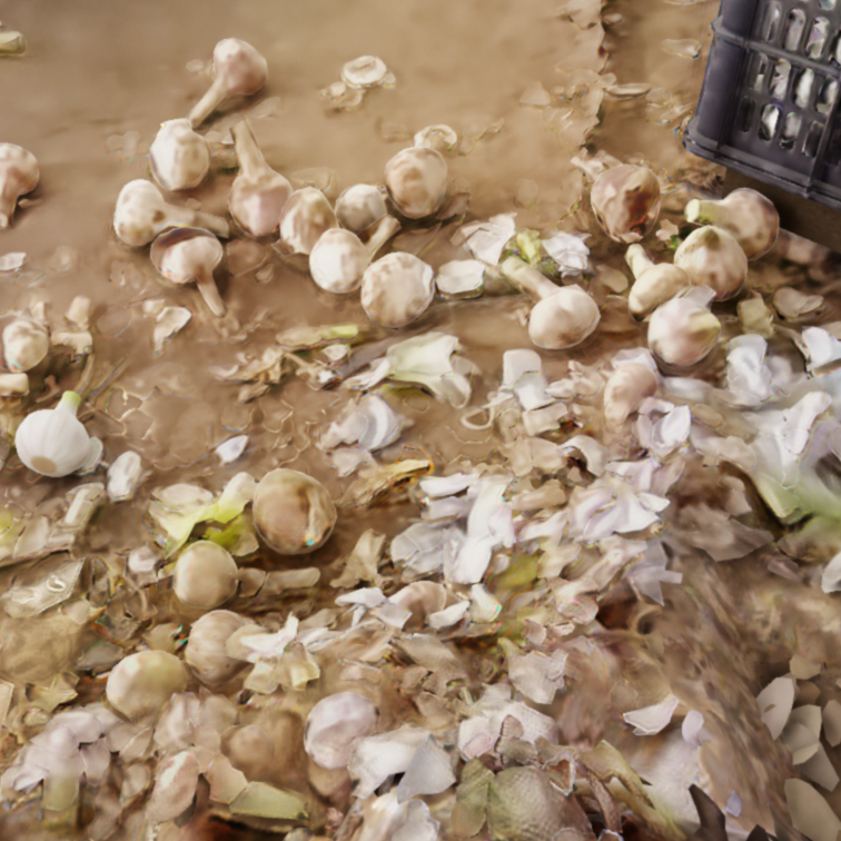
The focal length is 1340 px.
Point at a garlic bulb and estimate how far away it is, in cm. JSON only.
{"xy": [337, 741], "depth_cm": 68.0}
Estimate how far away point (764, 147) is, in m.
0.947
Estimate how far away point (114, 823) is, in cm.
72.6
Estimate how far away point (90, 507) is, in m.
0.866
